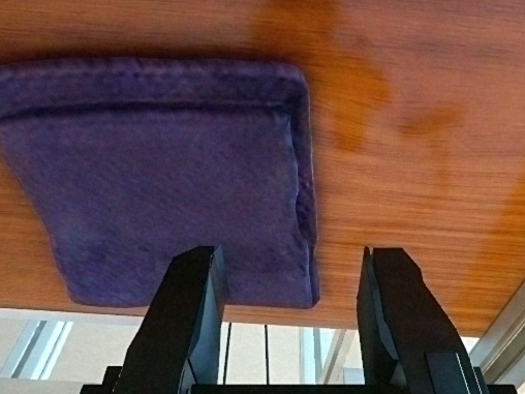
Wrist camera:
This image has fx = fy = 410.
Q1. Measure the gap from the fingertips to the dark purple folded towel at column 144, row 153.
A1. Around 5.9 centimeters.

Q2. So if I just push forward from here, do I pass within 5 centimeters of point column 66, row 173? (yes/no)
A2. No.

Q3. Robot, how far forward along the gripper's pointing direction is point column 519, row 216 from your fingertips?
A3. Around 3.8 centimeters.

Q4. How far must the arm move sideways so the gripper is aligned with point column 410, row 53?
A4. Right: 3.5 centimeters.

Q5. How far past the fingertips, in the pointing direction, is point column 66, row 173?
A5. Around 3.0 centimeters.

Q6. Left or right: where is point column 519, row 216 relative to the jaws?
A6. Right.

